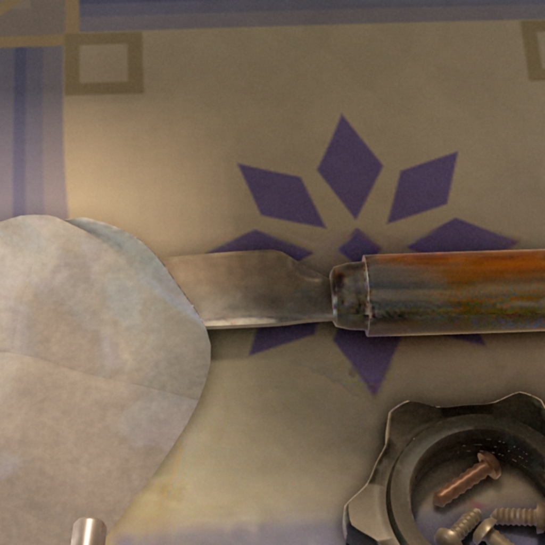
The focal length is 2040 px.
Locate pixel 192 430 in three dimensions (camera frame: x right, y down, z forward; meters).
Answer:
(-0.021, 0.043, 0.548)

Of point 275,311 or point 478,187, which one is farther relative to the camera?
point 478,187

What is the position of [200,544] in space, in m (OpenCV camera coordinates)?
(-0.019, 0.071, 0.530)

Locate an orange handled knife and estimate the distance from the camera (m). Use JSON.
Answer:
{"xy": [233, 294], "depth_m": 0.559}

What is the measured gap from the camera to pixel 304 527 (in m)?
0.534

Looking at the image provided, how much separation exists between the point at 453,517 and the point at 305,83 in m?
0.149

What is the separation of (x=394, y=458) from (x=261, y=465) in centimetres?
3.7

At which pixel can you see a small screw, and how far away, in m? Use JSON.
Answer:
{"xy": [473, 519], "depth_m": 0.531}

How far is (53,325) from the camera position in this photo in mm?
543

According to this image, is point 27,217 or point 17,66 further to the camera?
point 17,66

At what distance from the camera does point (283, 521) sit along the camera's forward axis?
0.534 m

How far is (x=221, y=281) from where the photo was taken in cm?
56.2

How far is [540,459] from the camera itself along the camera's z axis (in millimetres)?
533

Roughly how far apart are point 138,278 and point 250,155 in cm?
7.0

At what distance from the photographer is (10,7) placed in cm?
62.8

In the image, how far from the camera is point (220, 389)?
55.6cm

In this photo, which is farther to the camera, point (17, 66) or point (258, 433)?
point (17, 66)

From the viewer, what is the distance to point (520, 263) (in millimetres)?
557

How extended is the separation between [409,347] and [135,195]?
9.2 centimetres
